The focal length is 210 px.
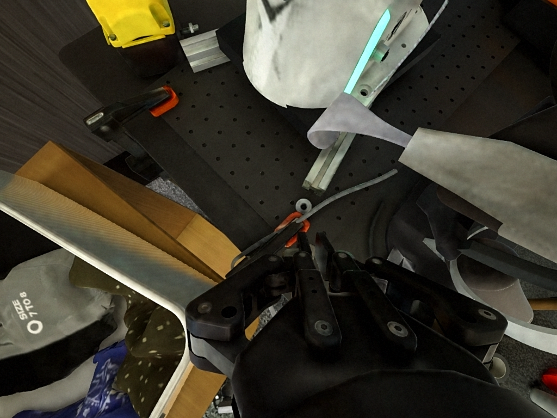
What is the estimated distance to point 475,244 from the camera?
136 mm

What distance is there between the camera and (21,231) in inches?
10.13

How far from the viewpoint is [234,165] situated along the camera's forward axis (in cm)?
24.9

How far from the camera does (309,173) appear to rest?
0.733 ft

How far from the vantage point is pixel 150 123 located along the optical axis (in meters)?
0.272

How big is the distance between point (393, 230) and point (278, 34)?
22.8cm

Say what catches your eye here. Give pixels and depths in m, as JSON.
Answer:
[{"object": "headset", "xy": [514, 180], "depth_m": 0.077}, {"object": "white box", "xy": [144, 266], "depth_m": 0.194}, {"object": "clamp", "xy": [99, 123], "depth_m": 0.221}]

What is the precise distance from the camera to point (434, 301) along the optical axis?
3.71 inches

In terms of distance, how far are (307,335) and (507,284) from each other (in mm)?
186

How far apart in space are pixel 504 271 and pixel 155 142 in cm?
36.1

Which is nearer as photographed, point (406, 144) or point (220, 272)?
point (406, 144)

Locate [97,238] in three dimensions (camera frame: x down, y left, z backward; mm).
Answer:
(28, 175, -198)

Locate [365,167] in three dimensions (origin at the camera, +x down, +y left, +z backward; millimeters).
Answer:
(-51, -107, -252)

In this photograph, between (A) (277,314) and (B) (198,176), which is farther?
(B) (198,176)

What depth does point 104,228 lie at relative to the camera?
0.242 m

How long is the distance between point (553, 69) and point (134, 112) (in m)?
0.383

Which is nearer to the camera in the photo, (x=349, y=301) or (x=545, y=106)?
(x=349, y=301)

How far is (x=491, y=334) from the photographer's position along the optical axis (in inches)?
3.06
